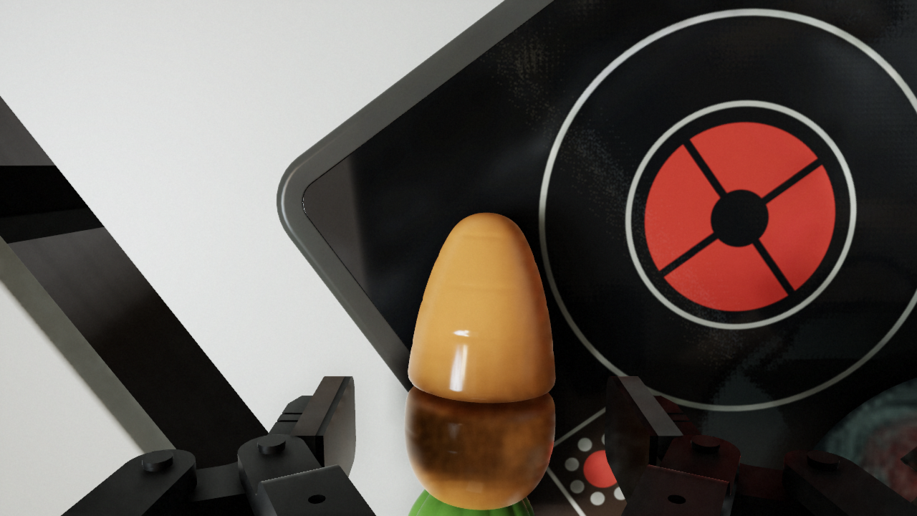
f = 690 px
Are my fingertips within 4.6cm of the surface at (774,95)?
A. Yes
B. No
B

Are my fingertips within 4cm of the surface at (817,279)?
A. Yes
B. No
B

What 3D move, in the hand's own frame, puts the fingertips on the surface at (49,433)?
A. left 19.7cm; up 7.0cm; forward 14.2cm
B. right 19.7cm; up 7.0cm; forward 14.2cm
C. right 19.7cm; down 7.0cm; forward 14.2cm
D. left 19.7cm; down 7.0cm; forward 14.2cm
D

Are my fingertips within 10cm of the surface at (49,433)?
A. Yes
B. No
B

